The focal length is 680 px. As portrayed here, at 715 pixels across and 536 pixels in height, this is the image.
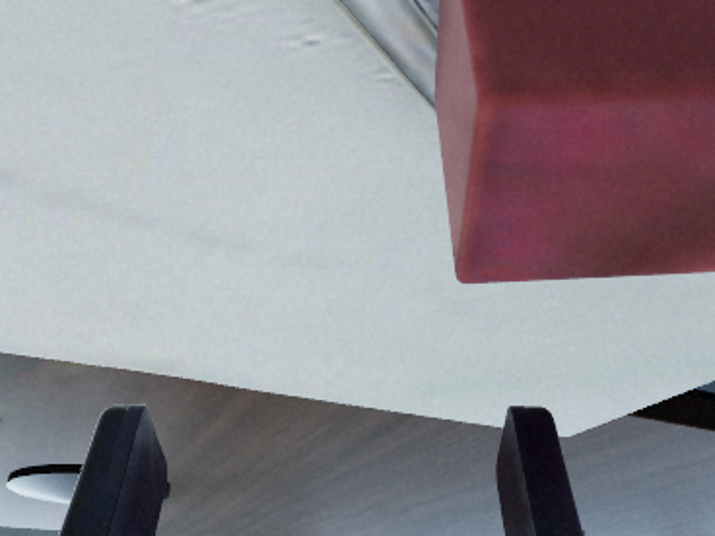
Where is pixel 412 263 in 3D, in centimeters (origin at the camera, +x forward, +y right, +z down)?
(25.3, 2.1, -0.2)

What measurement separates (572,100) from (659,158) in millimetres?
20

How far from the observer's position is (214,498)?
29.83 inches

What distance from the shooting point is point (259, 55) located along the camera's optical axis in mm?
163

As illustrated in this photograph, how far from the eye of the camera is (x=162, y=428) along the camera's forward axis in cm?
53.1

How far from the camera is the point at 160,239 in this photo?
23.9 cm

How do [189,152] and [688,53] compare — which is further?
[189,152]

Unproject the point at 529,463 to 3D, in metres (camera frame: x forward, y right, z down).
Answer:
(0.106, 0.026, 0.029)

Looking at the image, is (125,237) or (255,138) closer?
(255,138)

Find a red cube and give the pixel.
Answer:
(714,74)

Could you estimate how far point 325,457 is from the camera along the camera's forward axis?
23.91 inches

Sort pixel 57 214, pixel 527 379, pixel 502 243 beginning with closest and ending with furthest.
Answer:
pixel 502 243
pixel 57 214
pixel 527 379

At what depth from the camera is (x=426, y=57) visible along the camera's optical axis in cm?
14.5

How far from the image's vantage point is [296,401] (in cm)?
47.5

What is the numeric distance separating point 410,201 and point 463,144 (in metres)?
0.11

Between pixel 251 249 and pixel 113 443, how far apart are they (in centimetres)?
14.0

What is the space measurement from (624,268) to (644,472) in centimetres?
61.2

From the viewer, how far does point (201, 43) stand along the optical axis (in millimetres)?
160
